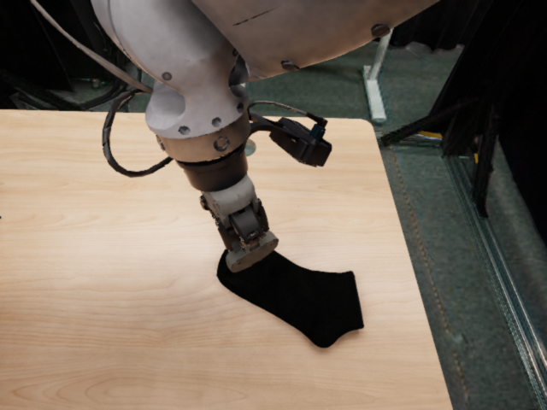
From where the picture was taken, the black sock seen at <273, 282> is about 404 mm away.
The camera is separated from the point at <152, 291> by 394 mm.
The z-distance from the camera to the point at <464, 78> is 1317 mm.
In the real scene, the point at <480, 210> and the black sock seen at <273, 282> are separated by 1163 mm, point to point.
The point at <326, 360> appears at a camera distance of 357 mm.
